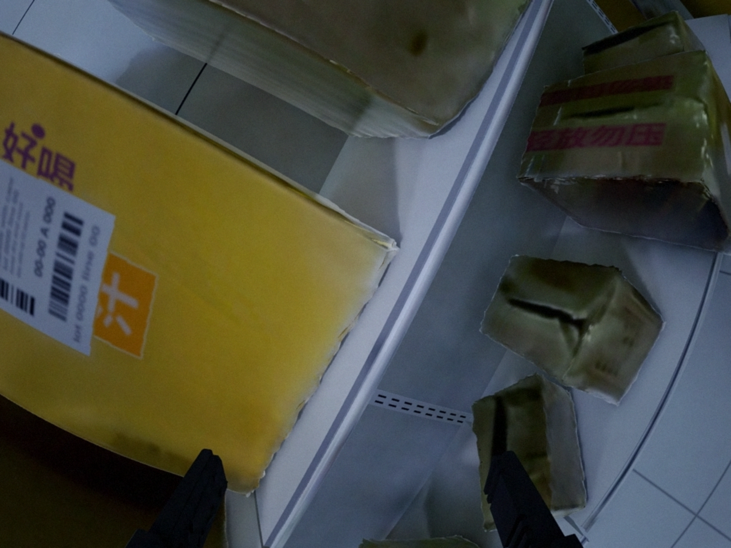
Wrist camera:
Input: Range to the brown box located at [613, 128]? In centimetres, please. Roughly is fine.
Output: Approximately 32 cm.
Input: is the camera less than 50 cm away from the spot at pixel [105, 459]
Return a boolean.
Output: True
Input: Give an estimate of the distance between the brown box located at [613, 128] and the spot at pixel [227, 468]. In centimetres, please. Roughly is fine.
Output: Approximately 49 cm.
